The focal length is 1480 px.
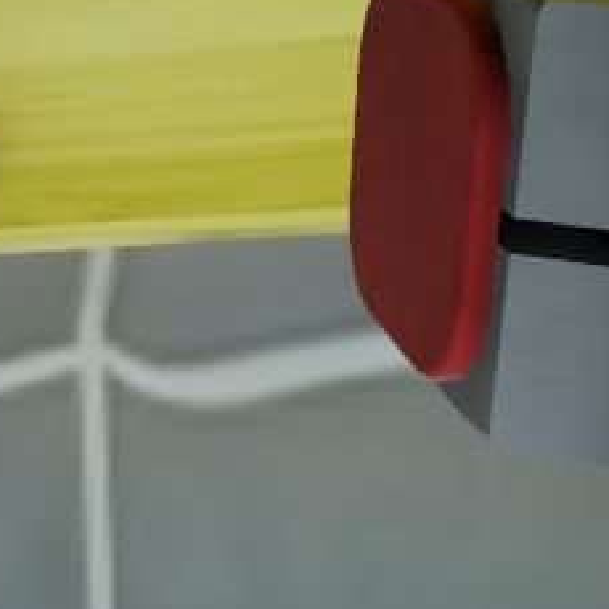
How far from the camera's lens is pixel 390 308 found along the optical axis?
0.128 meters

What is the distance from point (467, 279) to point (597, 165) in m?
0.013

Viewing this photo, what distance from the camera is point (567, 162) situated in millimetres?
106

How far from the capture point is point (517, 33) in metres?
0.106

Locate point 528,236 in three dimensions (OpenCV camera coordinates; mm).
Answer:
(17, -5, 113)

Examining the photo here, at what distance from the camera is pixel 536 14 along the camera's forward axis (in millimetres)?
103

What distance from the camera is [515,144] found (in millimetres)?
107

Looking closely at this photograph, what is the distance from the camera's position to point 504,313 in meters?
0.111

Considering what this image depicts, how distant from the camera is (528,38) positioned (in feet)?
0.343

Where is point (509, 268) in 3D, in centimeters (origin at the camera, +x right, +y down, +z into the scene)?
(1.5, -0.3, 10.9)

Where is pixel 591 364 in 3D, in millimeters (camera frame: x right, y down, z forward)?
(21, 4, 110)

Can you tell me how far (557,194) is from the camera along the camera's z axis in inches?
4.20

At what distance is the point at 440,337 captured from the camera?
0.382 feet
